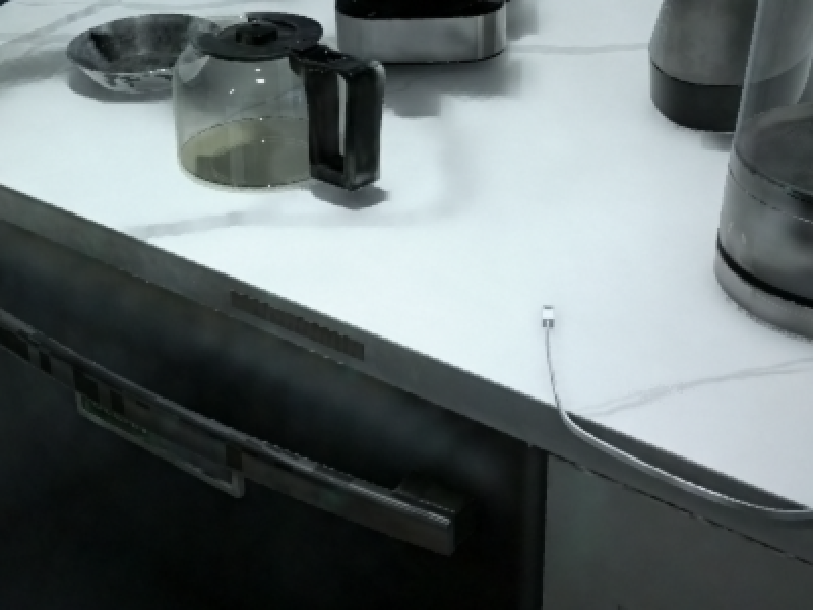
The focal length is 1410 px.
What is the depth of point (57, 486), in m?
1.17
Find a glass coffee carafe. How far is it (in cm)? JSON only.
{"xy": [263, 116], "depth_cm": 94.9}
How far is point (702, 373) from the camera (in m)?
0.76
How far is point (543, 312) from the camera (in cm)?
80.9
